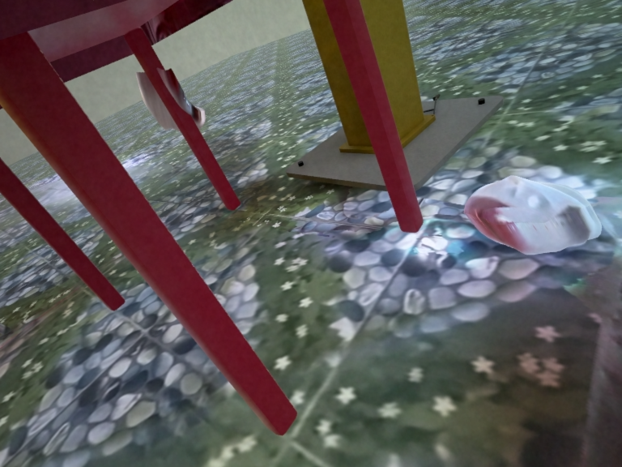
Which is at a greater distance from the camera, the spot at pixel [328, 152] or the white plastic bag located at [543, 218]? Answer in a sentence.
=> It's the spot at pixel [328, 152].
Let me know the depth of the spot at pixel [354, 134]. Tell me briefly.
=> Maybe 91.7 cm.
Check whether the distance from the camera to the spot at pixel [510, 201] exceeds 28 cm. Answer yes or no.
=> yes
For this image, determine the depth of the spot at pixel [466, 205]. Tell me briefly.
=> Depth: 52.9 cm.
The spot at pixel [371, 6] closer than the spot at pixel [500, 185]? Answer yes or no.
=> no
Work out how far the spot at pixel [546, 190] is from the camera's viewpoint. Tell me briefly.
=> Around 45.5 cm.
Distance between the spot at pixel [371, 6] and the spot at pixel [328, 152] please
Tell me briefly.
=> 38.3 cm or so.
